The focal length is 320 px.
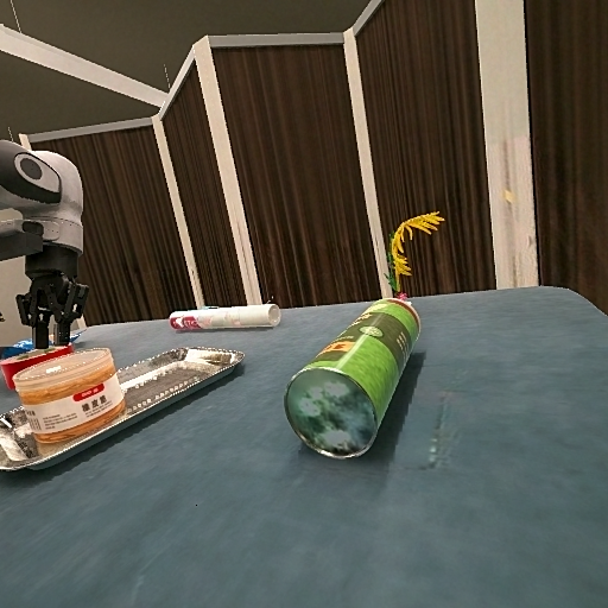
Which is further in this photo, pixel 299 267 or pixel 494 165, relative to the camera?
pixel 299 267

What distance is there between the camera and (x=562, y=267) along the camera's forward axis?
2.168 ft

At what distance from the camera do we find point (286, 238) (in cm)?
104.6

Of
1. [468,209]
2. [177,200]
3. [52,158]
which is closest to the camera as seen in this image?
[52,158]

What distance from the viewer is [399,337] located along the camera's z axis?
287 millimetres

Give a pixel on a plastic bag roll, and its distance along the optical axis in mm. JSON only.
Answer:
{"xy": [229, 315], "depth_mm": 668}

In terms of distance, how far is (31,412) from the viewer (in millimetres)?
302

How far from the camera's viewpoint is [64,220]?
0.560 metres

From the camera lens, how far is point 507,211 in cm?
68.8

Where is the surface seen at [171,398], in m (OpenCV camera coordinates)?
(-0.144, 0.103, 0.346)

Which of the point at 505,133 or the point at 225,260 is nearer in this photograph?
the point at 505,133

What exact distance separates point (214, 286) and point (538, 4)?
117.8 cm

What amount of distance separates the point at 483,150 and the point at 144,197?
1286 mm

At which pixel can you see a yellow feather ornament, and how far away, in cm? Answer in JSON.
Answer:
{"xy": [394, 240], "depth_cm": 50.6}

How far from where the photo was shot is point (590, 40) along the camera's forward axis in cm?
55.7

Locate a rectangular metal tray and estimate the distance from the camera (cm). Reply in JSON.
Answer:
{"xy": [207, 367], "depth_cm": 45.2}

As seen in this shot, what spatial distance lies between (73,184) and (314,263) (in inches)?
26.88

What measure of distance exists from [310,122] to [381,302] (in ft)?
2.882

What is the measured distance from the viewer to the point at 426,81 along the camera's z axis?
0.794m

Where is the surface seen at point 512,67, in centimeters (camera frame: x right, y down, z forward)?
(41.3, -47.0, 63.0)

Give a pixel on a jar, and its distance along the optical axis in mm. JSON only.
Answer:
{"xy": [50, 417], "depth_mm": 301}
